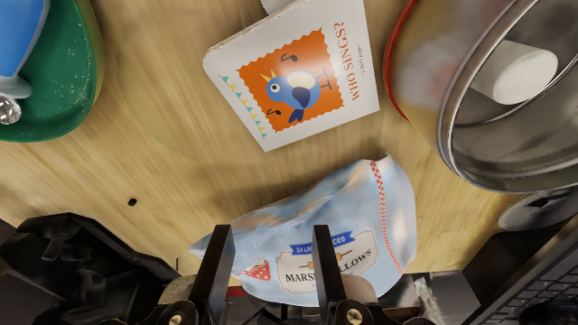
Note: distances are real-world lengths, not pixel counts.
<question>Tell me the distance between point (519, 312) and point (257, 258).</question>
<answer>34.7 centimetres.</answer>
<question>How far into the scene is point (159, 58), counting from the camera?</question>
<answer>15.7 centimetres.</answer>
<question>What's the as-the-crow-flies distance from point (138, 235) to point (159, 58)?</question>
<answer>24.9 centimetres.</answer>
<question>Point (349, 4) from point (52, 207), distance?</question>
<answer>37.2 centimetres.</answer>
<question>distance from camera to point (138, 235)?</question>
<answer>29.7 centimetres.</answer>
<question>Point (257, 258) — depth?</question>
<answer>20.2 centimetres.</answer>
